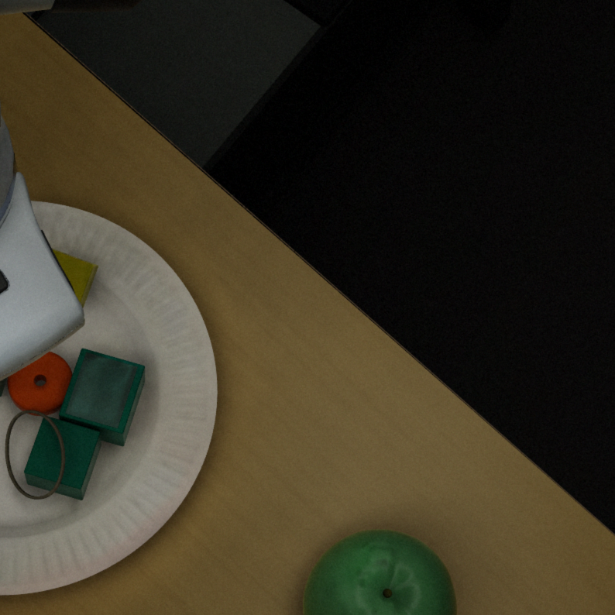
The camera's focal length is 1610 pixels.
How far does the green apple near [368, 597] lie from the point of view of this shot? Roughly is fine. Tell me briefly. Somewhere near 0.80 m.
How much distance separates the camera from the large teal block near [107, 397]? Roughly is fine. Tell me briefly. Depth: 0.87 m.
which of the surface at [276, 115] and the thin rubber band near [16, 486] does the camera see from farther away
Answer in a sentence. I think the surface at [276, 115].
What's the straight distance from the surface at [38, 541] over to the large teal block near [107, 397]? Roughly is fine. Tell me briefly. ~0.08 m
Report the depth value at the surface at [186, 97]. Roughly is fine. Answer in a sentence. The depth is 1.10 m.
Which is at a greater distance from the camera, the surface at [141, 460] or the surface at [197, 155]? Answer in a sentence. My answer is the surface at [197, 155].
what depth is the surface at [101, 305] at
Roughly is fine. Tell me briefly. Roughly 0.92 m.
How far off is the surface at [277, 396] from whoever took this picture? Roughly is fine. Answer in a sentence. It's roughly 0.91 m from the lens.
